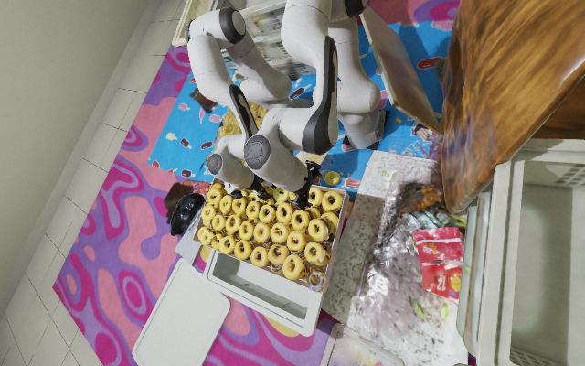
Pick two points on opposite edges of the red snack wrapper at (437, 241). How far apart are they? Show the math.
Actual size ≈ 11.1 cm
Edge pixels: (436, 227), (439, 259)
Apparent size = √((439 - 436)² + (259 - 227)²) = 32 px
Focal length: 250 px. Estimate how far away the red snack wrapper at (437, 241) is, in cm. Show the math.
Distance from the camera = focal length · actual size / apparent size = 250 · 11.1 / 32 = 86.7 cm
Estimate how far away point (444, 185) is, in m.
0.935
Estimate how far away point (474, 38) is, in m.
0.644
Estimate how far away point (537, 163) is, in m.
0.548
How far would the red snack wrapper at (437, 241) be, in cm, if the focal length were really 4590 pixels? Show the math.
Distance from the camera = focal length · actual size / apparent size = 4590 · 11.1 / 32 = 1592.2 cm
